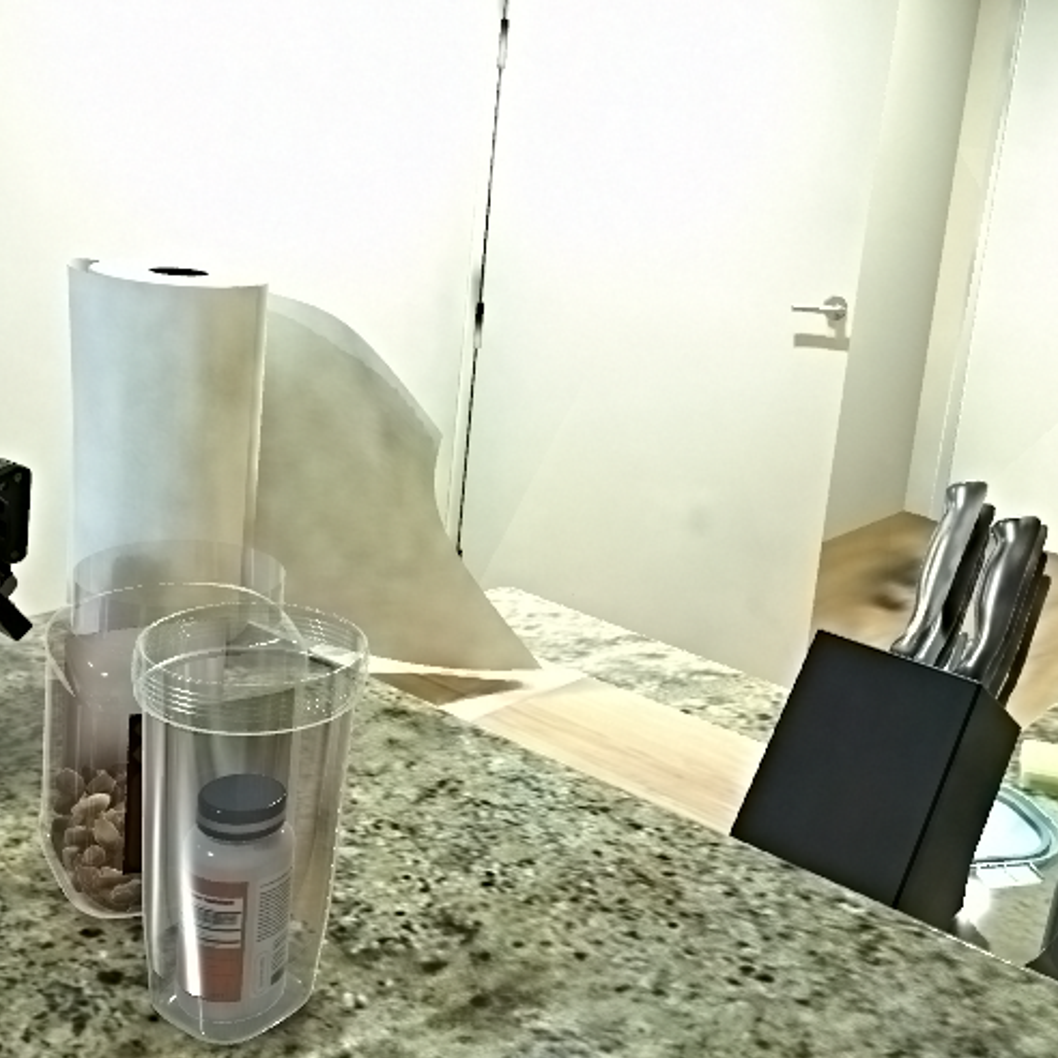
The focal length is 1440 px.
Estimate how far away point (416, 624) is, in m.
1.297
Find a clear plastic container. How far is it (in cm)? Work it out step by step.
Pixel: (233, 940)
Edges: (190, 1034), (260, 602)
Span in pixels = √((260 − 190)² + (1034 − 602)²) = 438 px
Actual span ≈ 19.6 cm
Depth = focal length × actual span ÷ span in pixels = 1440 × 19.6 ÷ 438 = 64.4 cm
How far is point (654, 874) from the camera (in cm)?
85.6
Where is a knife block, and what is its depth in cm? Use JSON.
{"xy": [902, 816], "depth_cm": 91.6}
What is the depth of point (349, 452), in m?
1.233
